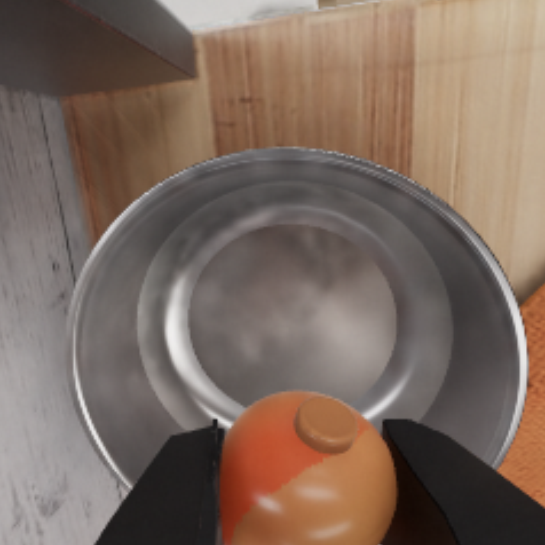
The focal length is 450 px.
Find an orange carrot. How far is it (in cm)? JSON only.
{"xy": [273, 468], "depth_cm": 7.1}
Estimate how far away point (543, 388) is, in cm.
14.5
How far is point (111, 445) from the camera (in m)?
0.137
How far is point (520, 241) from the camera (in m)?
0.141
